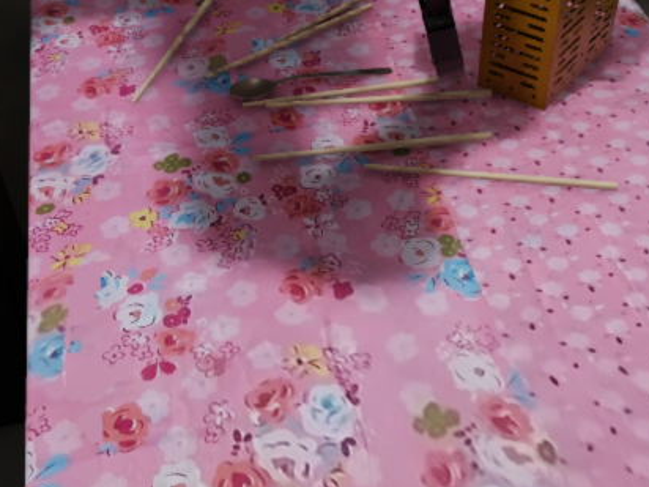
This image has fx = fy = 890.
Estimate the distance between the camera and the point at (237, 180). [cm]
About 80.1 cm

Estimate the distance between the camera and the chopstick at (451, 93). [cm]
About 87.5 cm

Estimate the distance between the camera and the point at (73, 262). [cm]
About 73.1 cm

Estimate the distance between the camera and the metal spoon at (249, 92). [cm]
About 89.7 cm

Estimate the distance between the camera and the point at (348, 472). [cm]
About 58.0 cm

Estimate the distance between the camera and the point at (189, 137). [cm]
About 84.8 cm

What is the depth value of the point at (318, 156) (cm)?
About 82.1 cm

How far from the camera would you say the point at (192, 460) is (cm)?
About 59.1 cm

